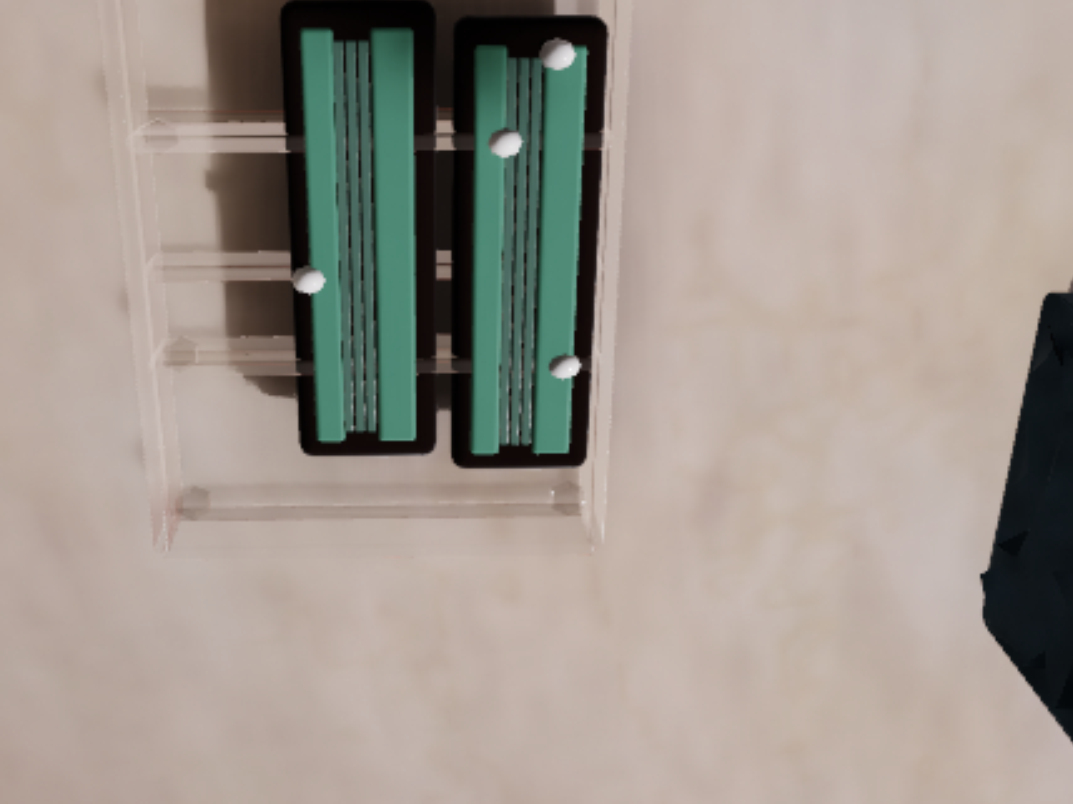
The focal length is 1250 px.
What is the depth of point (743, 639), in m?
0.131
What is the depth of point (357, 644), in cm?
13.0
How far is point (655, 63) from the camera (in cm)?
10.8
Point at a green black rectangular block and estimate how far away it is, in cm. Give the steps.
Position in the image: (510, 281)
Edge pixels: (530, 15), (530, 468)
Size in pixels = 468 − 15 = 453 px
Real size ≈ 4.0 cm
Depth = focal length × real size / size in pixels = 1250 × 4.0 / 453 = 11.0 cm
